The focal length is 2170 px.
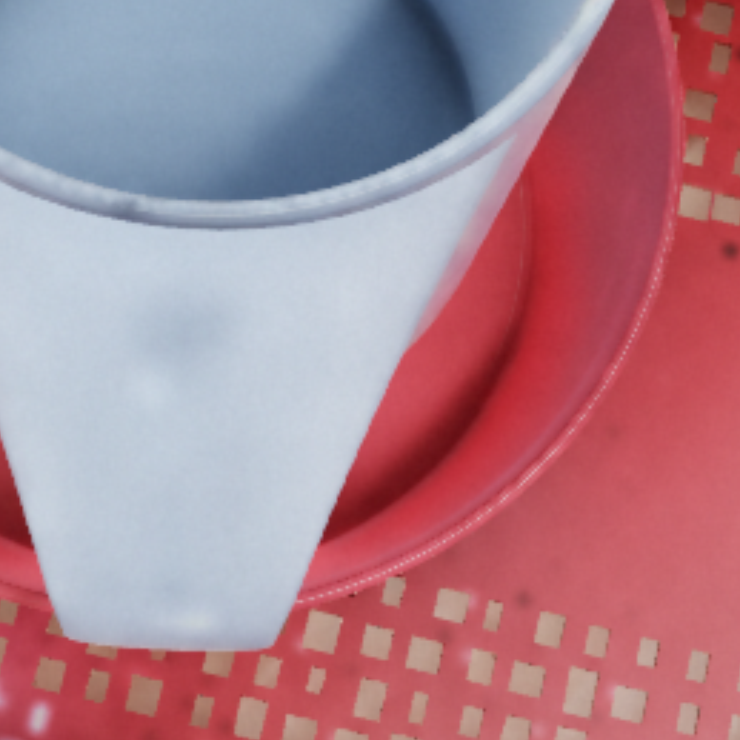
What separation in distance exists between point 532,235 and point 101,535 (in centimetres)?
11.1

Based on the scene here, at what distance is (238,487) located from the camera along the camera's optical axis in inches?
7.54

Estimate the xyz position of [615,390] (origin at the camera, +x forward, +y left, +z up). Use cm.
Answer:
(29.5, -3.3, -0.3)

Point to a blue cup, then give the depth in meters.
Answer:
[292, 7], 0.290 meters

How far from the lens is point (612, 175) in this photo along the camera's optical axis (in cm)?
26.4

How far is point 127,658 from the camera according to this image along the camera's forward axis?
11.07 inches

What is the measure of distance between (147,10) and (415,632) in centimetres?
9.0

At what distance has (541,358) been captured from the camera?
27.0 cm

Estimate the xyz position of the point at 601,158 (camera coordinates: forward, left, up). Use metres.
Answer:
(0.268, -0.029, 0.026)

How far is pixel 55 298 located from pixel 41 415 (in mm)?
11

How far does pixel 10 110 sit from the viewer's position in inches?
11.16

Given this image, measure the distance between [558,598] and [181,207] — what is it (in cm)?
12.3

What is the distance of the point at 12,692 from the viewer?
0.915 ft

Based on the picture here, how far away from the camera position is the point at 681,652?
0.288 metres

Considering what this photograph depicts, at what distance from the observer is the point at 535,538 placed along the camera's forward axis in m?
0.289
